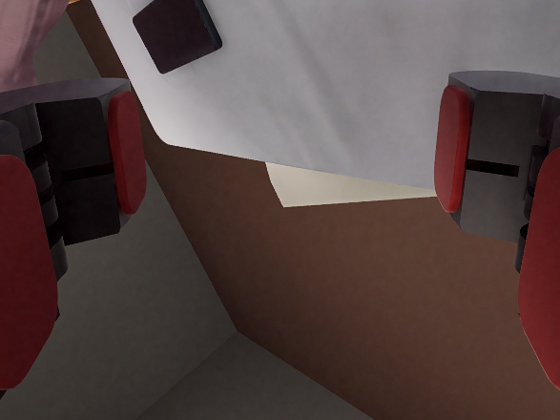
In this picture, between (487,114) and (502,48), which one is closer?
(487,114)

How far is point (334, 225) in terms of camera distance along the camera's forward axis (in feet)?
6.588

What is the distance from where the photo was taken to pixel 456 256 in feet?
5.138

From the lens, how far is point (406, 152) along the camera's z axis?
387 millimetres

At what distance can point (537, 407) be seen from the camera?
1.689 metres

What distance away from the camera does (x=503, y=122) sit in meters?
0.119

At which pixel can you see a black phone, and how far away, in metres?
[173, 37], 0.538 metres

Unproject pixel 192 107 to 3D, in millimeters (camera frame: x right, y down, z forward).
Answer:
(-111, -130, 621)

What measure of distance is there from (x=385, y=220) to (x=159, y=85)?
4.006 feet

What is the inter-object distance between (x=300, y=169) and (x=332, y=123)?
43.9cm

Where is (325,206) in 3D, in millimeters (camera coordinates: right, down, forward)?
(186, -13, 1975)

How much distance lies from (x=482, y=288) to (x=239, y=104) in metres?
1.294

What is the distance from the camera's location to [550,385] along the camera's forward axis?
1.575 meters

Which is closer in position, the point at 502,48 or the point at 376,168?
the point at 502,48

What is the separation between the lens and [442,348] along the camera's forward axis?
1.927 meters

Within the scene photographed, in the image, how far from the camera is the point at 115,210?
0.135 m

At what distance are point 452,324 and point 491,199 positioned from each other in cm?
180.6

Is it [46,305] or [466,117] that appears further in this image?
[466,117]
